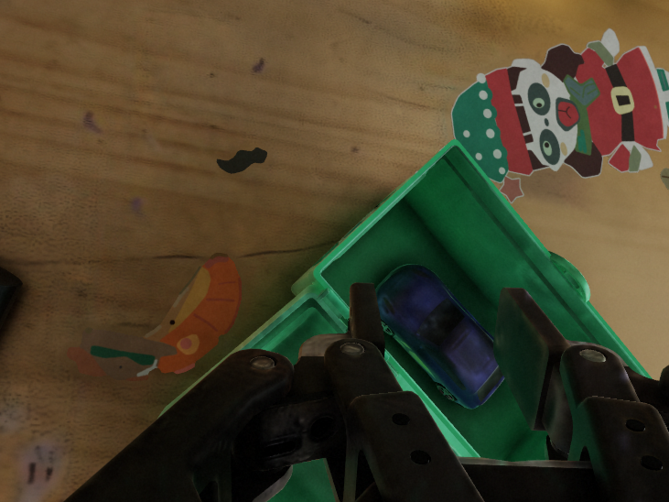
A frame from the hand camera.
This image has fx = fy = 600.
Relative to the camera, the blue toy car seen at <408, 318> sits at a depth of 10.0 inches.
Relative to the camera, the spot at <150, 3> sits at a depth of 10.0 inches.
Relative to the camera, the spot at <476, 293> sits at a depth of 11.1 inches.
Relative to the camera, the spot at <549, 107> sits at a depth of 12.2 inches.
Relative to the camera, the spot at <150, 489> sits at a depth of 3.3 inches.
Relative to the camera, the spot at <355, 402> sits at a depth of 3.9 inches.
The spot at <501, 197> has a depth from the camera of 8.9 inches.
